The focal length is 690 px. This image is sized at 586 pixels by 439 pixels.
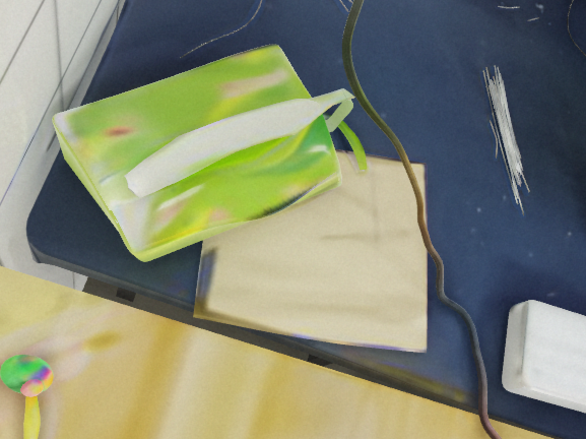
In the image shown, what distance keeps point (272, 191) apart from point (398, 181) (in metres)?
0.130

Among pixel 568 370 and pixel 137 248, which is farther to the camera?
pixel 568 370

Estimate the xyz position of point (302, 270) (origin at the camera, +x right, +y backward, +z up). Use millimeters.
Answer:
(6, -482, -36)

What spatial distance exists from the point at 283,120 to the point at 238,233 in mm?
99

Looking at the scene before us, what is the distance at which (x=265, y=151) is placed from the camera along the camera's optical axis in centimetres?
42.6

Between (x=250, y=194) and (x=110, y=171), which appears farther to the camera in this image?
(x=250, y=194)

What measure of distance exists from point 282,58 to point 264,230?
0.386 ft

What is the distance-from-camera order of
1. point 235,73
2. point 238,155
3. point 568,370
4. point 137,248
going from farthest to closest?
1. point 568,370
2. point 235,73
3. point 238,155
4. point 137,248

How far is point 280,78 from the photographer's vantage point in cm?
44.8

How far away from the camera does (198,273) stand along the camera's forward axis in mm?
461

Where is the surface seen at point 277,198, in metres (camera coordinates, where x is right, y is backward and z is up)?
(-0.010, -0.438, 0.013)

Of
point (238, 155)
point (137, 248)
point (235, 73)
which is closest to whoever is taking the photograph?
point (137, 248)

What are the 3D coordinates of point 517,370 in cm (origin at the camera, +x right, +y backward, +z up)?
(15.8, -48.1, -10.6)

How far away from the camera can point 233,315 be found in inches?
18.09

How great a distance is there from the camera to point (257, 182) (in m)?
0.428

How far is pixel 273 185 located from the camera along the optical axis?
17.07 inches

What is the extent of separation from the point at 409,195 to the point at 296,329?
0.454 ft

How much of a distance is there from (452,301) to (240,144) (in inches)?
8.13

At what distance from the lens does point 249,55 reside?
1.501ft

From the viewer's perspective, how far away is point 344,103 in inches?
18.42

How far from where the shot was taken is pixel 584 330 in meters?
0.502

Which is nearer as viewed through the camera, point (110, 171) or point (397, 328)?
point (110, 171)

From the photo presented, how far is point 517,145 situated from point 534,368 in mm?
186
